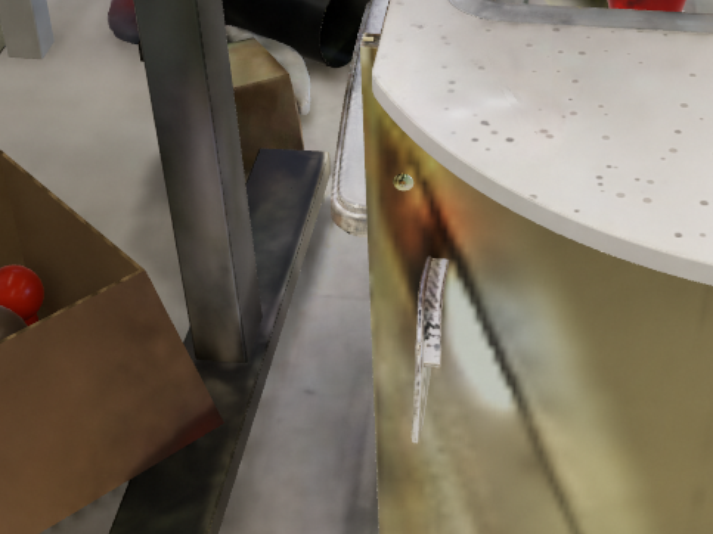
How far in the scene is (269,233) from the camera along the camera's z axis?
130.8cm

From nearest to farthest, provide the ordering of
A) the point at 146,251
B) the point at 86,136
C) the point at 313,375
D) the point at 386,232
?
1. the point at 386,232
2. the point at 313,375
3. the point at 146,251
4. the point at 86,136

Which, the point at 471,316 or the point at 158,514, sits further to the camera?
the point at 158,514

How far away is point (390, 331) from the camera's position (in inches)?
27.21

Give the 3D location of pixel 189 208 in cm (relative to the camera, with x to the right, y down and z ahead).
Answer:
(-13.1, -4.6, 107.0)

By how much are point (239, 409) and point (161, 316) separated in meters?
0.108

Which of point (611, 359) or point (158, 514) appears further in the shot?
point (158, 514)

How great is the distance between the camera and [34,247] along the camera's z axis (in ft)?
4.100

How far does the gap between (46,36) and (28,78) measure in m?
0.071

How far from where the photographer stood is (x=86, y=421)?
1037 millimetres

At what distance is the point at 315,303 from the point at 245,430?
8.39 inches

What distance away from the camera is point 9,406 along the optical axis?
39.82 inches

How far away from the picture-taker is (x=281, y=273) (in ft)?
4.134

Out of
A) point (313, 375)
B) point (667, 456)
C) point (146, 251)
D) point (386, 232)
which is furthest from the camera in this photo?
point (146, 251)

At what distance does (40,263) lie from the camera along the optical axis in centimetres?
125.7

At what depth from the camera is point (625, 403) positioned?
2.294ft

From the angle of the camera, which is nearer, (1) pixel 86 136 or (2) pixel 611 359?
(2) pixel 611 359

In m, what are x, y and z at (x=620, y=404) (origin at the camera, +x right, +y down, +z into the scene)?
(0.137, 0.071, 0.700)

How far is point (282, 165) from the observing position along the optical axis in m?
1.396

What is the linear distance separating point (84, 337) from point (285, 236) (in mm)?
304

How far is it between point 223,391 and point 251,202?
267 mm

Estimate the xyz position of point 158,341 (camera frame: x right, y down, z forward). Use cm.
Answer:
(-15.6, 5.9, 107.5)

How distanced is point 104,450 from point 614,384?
0.483 metres
